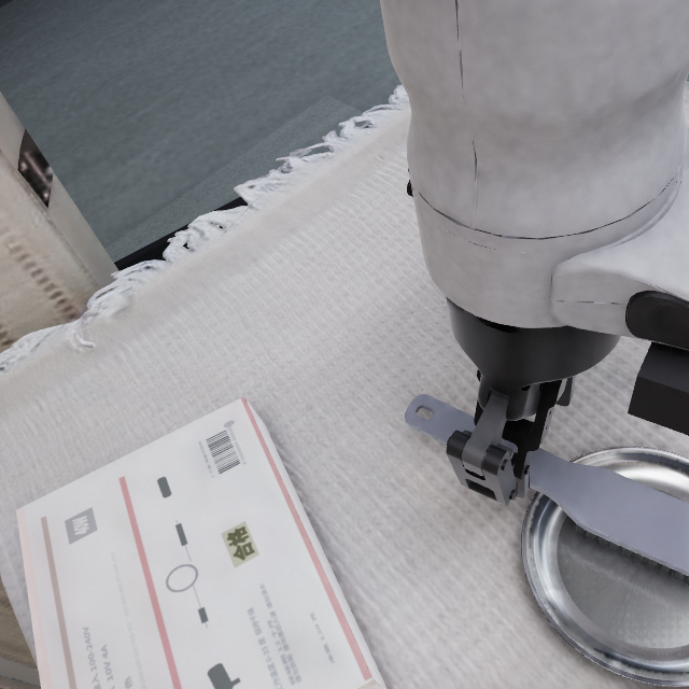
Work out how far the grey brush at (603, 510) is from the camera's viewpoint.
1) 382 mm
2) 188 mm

1

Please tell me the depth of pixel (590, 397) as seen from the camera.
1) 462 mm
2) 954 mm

1

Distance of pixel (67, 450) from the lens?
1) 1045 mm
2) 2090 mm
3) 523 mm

3

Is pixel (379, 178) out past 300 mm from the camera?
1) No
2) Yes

2

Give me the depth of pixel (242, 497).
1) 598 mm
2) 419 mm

2

